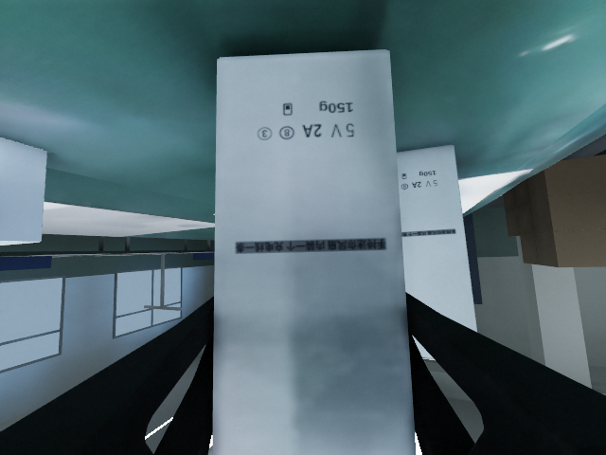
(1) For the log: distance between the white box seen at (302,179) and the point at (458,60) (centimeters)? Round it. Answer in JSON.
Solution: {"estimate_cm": 10}
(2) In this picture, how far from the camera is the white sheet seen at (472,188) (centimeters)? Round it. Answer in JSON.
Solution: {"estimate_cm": 38}
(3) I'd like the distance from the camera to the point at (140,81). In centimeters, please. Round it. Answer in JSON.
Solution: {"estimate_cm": 12}
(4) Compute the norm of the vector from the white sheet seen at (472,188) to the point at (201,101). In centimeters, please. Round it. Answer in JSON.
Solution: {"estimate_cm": 40}
